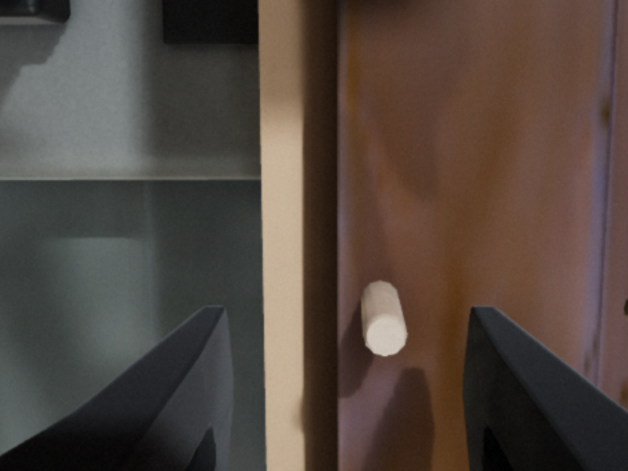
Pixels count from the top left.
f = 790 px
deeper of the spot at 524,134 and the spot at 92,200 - the spot at 92,200
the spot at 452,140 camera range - 11.4 cm
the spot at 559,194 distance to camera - 11.5 cm
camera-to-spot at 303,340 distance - 14.4 cm
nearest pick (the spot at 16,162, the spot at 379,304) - the spot at 379,304
